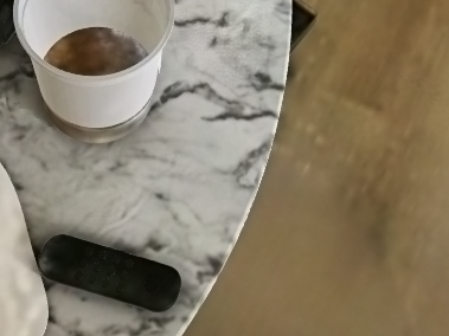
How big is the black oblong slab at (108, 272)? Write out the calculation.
Physical size ≈ 10.9 cm
Edge pixels: (40, 251), (179, 294)
Size in pixels = √((179 - 40)² + (294 - 251)²) = 145 px
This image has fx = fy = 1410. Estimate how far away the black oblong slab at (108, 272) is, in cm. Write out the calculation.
Depth = focal length · physical size / size in pixels = 1410 · 10.9 / 145 = 106.0 cm
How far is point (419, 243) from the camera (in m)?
1.86
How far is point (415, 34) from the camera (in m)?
2.01
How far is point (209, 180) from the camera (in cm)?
110.3
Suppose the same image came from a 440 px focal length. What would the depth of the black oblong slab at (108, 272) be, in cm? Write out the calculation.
Depth = focal length · physical size / size in pixels = 440 · 10.9 / 145 = 33.1 cm
